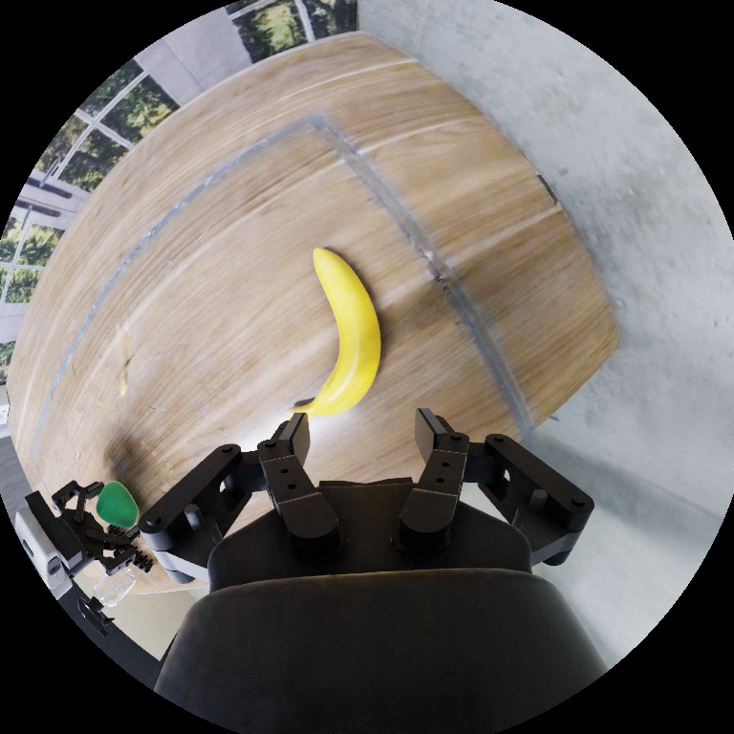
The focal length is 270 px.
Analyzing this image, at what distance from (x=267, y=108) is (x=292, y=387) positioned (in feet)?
1.289

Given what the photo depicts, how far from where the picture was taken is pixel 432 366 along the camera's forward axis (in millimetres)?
266

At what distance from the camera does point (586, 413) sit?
0.421m

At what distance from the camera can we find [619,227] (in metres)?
0.183

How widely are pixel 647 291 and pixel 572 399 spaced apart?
1.076ft

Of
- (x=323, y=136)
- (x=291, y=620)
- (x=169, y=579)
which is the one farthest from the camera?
(x=169, y=579)

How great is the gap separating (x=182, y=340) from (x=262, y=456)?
0.815 ft

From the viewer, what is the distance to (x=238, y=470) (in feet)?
0.311

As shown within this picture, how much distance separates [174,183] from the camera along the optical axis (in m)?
0.239

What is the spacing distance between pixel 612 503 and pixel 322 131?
36.24 inches

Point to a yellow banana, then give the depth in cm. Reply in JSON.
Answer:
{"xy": [357, 308], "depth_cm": 22.7}

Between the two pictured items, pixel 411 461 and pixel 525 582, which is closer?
pixel 525 582

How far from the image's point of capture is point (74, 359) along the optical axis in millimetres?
256

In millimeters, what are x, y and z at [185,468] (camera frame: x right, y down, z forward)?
(-233, 131, 272)

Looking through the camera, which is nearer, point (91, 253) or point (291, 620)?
point (291, 620)

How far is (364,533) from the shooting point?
0.192 ft

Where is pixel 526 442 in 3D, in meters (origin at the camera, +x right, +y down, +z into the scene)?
(0.563, 0.266, 0.807)

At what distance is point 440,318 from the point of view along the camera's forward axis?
262 mm
